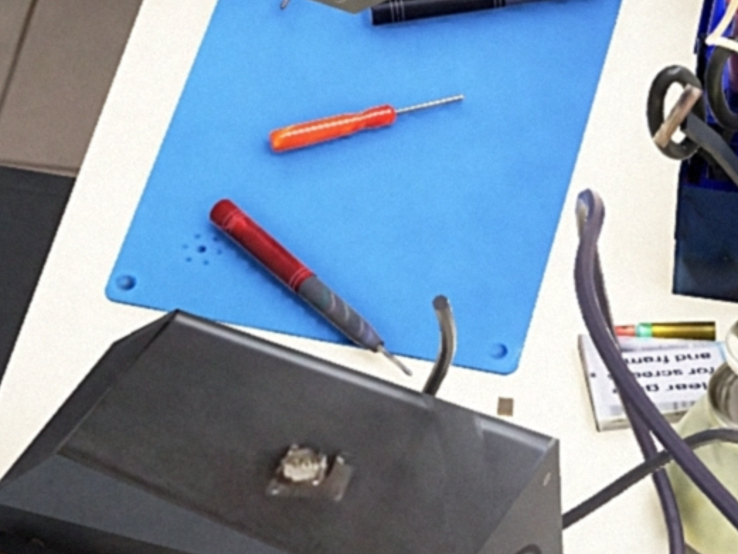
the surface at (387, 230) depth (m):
1.42
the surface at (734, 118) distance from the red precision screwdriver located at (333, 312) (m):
0.20
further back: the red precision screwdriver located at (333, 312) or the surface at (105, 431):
red precision screwdriver located at (333, 312)
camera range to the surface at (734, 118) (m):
1.33
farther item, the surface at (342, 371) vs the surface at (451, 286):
surface at (451, 286)
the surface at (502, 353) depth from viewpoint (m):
1.38
